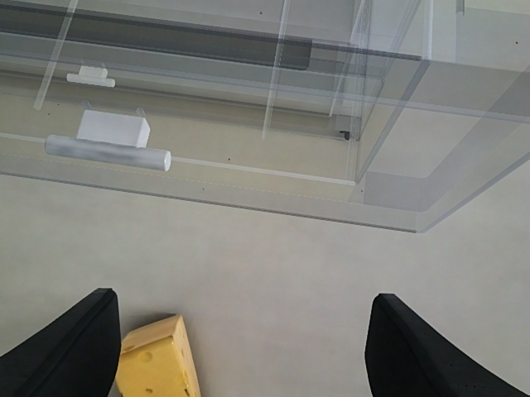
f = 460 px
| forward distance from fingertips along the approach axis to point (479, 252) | 146 mm |
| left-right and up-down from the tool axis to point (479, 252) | 142 mm right; 58 mm down |
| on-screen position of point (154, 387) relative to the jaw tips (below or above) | below |
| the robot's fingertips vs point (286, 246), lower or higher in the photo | lower |
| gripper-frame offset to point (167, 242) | 51 mm left; 53 mm down; 153 mm forward |
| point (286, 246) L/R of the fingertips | right |
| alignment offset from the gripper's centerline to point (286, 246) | 22 mm right; 55 mm down |
